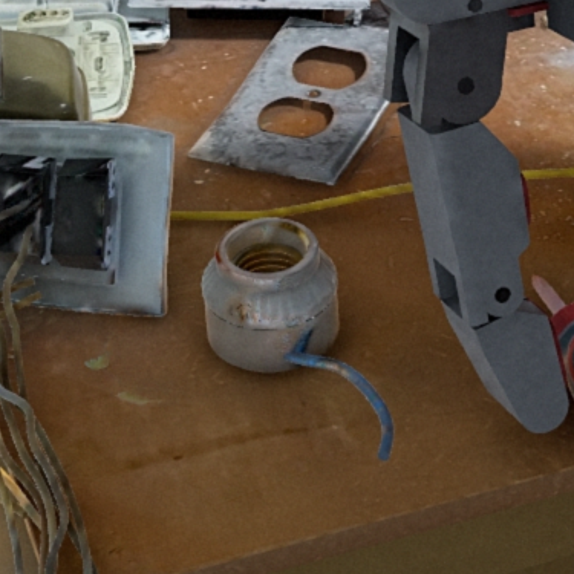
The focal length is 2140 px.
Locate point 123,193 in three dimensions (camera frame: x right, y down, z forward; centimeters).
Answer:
(-6.5, -3.7, 84.9)

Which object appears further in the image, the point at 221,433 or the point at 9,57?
the point at 9,57

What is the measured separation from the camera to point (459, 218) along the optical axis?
72.4cm

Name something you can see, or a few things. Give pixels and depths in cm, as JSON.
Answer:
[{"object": "gray switch plate", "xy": [107, 219], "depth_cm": 83.7}, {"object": "lamp socket", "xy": [270, 280], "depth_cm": 80.3}, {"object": "gray metal cover plate", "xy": [332, 155], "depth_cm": 93.0}]

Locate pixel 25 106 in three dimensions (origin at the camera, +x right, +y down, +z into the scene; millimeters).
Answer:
(-107, -74, 876)

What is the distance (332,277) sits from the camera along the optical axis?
82.2 cm

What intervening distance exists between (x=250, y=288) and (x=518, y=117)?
204 mm

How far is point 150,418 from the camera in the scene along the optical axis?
80.8cm

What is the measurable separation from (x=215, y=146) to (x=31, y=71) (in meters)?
0.090

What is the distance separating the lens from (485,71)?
0.709 meters

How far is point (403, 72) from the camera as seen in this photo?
727 mm

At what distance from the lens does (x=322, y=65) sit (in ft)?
3.275

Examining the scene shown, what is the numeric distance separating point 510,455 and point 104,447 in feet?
0.494

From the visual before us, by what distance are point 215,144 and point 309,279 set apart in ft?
0.489

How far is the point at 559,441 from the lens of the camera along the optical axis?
78.4 cm

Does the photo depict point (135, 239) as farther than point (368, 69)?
No

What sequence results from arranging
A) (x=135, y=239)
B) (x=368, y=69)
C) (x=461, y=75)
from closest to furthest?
1. (x=461, y=75)
2. (x=135, y=239)
3. (x=368, y=69)

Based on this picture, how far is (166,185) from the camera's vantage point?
843 millimetres
